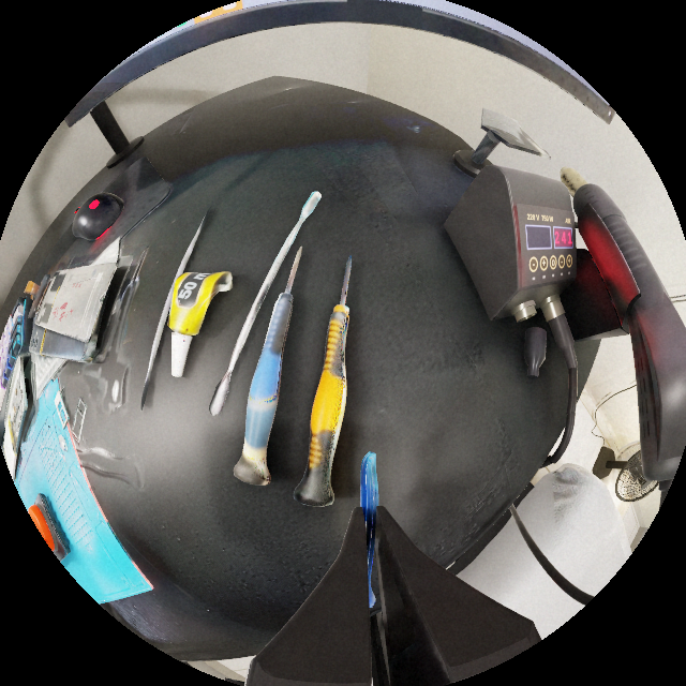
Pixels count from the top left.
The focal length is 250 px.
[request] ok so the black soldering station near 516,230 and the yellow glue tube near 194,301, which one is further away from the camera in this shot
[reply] the yellow glue tube
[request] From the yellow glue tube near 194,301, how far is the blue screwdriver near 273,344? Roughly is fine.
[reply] 5 cm
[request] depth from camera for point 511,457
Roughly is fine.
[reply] 12 cm
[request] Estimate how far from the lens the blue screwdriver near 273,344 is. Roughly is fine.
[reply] 12 cm
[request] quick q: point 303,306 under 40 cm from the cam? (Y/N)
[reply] Y
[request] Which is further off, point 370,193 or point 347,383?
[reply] point 370,193
